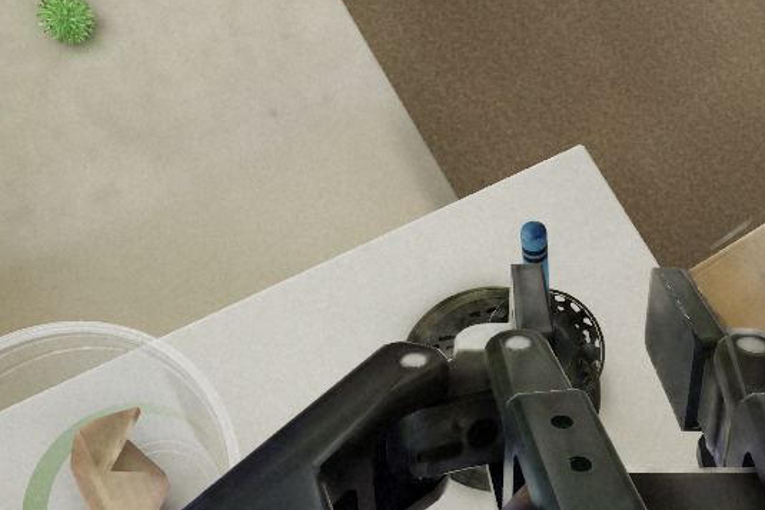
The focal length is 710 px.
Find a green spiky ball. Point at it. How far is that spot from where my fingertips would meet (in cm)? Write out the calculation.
Where the fingertips would meet: at (590, 306), depth ~ 17.2 cm
Green spiky ball: at (73, 26), depth ~ 54.7 cm
Forward = object depth - fingertip depth = 54.7 - 17.2 = 37.5 cm
Right of the fingertips ~ -33.4 cm
Down from the fingertips ~ -20.8 cm
Total distance = sqrt(forward**2 + right**2 + down**2) = sqrt(37.5**2 + (-33.4)**2 + (-20.8)**2) = 54.4 cm
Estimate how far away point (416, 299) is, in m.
0.333
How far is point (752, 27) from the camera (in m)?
1.810
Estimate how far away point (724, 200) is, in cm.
164.5
